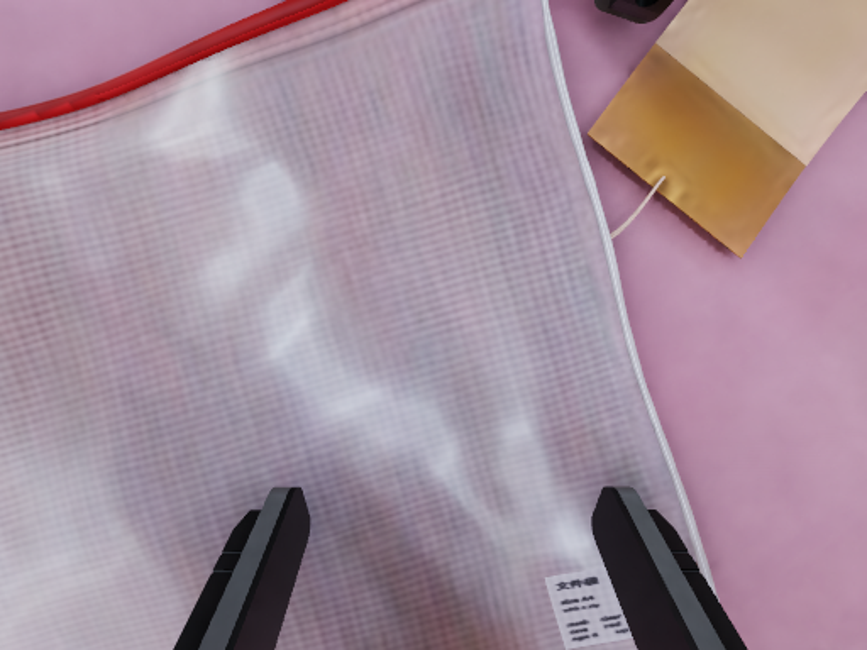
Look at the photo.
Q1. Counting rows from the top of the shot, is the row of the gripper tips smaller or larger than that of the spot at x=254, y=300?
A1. Larger.

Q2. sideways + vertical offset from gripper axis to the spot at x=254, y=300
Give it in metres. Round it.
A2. 0.07 metres left, 0.04 metres up.

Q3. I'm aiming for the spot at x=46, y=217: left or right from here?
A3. Left.

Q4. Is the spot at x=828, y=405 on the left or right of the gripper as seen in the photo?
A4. Right.

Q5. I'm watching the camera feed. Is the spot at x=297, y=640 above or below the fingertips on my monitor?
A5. Below.

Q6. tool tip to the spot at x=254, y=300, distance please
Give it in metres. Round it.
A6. 0.09 metres.

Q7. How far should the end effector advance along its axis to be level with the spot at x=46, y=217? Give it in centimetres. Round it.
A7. 5 centimetres.

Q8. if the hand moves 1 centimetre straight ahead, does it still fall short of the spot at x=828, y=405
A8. Yes.

